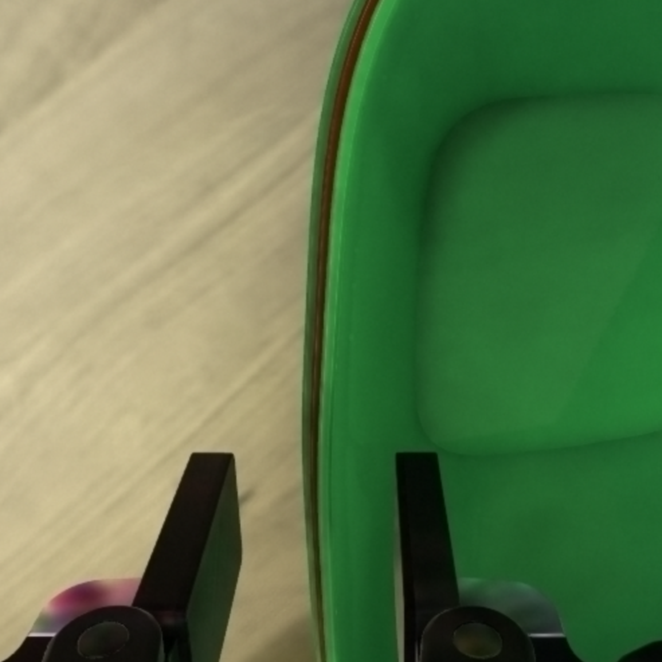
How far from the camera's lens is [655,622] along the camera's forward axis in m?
0.207

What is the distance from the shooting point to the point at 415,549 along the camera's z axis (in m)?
0.097

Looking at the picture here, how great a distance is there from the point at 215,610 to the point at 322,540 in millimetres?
26

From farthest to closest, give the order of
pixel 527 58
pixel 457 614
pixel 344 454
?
pixel 527 58 > pixel 344 454 > pixel 457 614

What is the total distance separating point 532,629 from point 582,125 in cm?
14.9

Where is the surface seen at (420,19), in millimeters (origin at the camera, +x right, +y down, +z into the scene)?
(16, -54, 133)

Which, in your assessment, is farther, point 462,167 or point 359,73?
point 462,167

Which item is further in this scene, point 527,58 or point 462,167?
point 462,167

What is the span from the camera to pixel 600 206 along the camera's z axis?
8.24 inches

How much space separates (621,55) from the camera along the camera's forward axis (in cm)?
18.1

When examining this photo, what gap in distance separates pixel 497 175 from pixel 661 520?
11.7 centimetres

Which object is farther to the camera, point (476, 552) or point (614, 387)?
point (614, 387)

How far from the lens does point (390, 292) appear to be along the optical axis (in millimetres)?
181

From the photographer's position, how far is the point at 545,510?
0.735 ft

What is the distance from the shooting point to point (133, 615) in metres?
0.085

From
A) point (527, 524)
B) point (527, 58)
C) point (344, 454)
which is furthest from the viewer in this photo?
point (527, 524)

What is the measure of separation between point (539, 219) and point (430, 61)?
6.8 centimetres

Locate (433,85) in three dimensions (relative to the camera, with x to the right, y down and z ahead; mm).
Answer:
(22, -53, 165)

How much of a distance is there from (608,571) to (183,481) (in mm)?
151

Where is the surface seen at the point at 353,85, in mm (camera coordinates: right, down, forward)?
(3, -33, 102)

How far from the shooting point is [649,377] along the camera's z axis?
0.772 feet

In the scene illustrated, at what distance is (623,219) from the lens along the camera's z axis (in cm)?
21.3

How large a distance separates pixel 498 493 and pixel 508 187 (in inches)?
3.53
